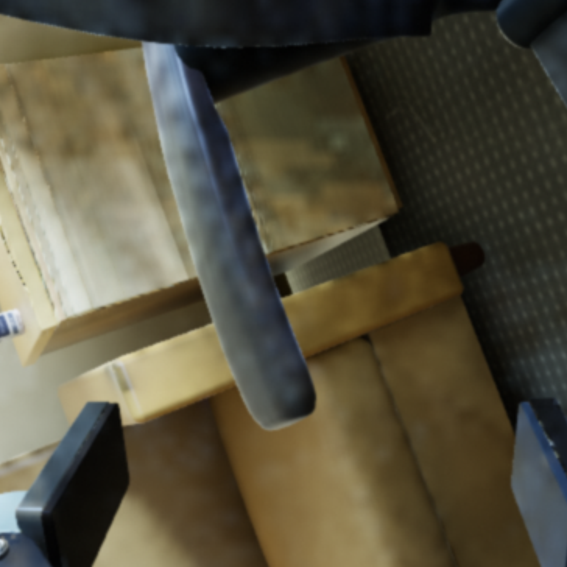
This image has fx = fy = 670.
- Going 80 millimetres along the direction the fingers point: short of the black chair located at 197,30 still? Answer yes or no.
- yes
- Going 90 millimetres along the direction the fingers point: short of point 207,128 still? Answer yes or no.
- yes
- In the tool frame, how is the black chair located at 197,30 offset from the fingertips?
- left by 61 millimetres, up by 89 millimetres and forward by 186 millimetres
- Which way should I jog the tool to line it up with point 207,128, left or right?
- left
